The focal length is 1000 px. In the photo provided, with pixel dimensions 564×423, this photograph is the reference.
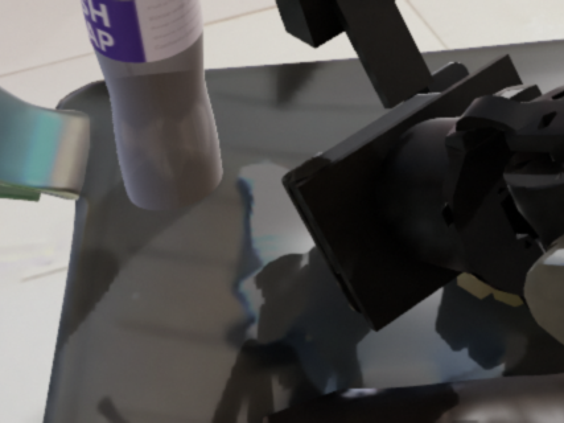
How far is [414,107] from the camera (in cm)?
39.9

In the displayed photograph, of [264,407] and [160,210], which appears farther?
[160,210]

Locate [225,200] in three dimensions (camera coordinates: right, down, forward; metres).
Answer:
(-0.031, -0.006, 0.549)

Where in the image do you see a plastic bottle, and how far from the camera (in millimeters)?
(155,122), 506 millimeters

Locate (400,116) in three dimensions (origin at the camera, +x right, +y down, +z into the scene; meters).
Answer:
(0.047, -0.038, 0.399)

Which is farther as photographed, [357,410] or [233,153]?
[233,153]

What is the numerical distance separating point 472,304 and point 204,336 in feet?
0.454

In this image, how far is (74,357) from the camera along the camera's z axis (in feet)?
1.632

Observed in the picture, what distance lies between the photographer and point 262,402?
1.594ft

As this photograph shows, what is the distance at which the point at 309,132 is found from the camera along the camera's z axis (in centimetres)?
59.9

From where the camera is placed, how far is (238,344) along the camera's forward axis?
496mm

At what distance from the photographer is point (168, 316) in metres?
0.502

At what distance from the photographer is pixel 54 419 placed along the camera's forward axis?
478mm

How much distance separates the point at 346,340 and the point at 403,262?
0.123m

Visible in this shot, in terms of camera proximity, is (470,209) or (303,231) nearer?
(470,209)

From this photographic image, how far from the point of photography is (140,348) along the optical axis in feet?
1.624

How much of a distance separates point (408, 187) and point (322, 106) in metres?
0.267

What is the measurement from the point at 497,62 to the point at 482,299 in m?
0.162
